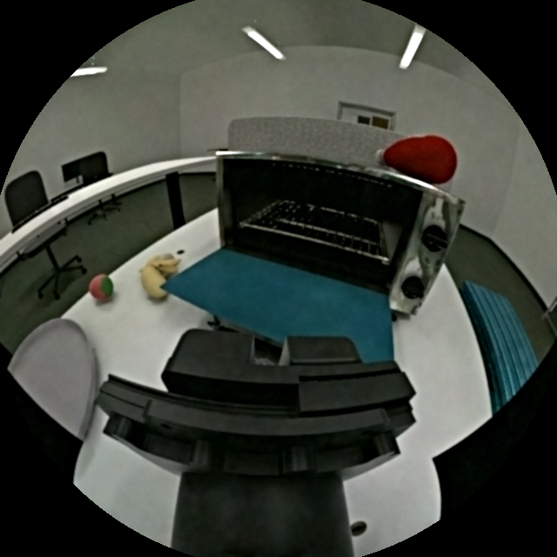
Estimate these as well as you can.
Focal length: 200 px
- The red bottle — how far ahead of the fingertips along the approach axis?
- about 0.113 m
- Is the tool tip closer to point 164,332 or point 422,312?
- point 164,332
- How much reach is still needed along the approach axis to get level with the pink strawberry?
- about 0.118 m
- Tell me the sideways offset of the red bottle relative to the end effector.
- 0.216 m right
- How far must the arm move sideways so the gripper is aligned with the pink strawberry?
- 0.294 m left
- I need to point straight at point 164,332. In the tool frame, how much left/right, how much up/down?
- 0.146 m left / 0.048 m down
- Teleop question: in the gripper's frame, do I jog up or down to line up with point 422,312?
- down
